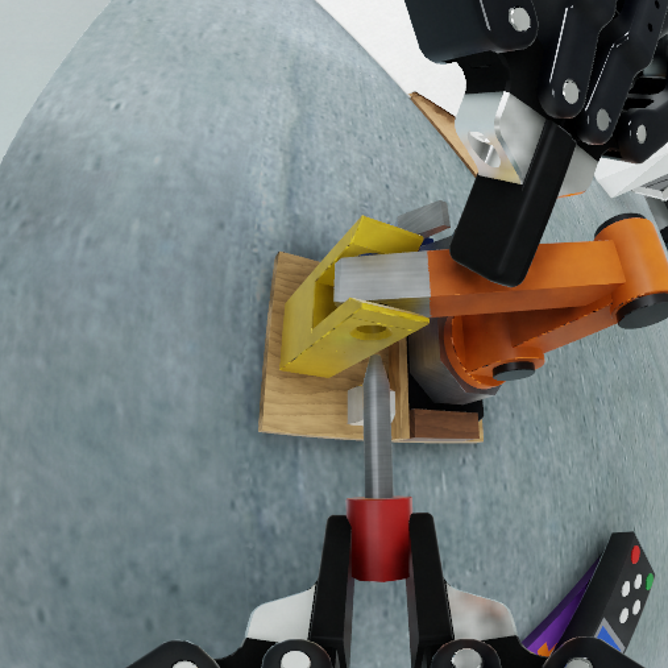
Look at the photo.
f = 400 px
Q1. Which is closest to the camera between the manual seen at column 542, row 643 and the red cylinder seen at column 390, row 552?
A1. The red cylinder.

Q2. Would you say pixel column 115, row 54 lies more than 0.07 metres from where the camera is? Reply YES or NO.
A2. YES.

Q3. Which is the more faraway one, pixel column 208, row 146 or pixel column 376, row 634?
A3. Pixel column 208, row 146.

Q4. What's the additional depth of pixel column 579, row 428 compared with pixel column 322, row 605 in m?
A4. Approximately 0.15 metres.

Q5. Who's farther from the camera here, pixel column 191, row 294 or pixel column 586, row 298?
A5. Pixel column 191, row 294.

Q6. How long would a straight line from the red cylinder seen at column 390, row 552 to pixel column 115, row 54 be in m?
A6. Approximately 0.25 metres.

